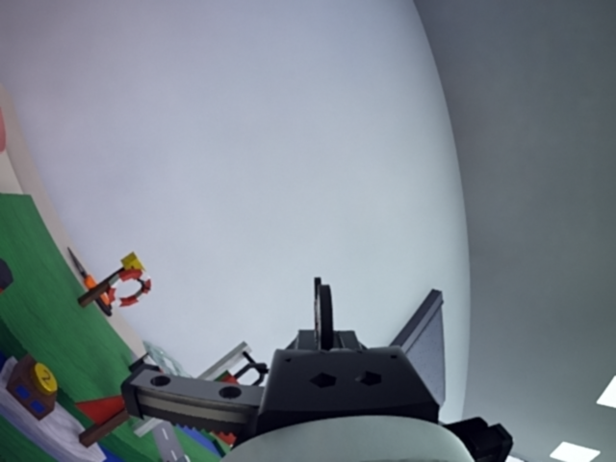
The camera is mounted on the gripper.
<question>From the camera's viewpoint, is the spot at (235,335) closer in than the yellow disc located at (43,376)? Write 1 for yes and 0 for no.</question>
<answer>0</answer>
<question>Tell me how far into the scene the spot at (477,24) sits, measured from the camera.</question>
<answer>From where the picture was taken, the spot at (477,24) is about 109.9 cm away.</answer>
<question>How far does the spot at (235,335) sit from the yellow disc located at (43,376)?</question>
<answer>Measured in 3D, the distance from the yellow disc located at (43,376) to the spot at (235,335) is 77.1 cm.</answer>
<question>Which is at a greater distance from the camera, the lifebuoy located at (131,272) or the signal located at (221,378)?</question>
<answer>In terms of distance to the camera, between the lifebuoy located at (131,272) and the signal located at (221,378) the larger belongs to the lifebuoy.</answer>
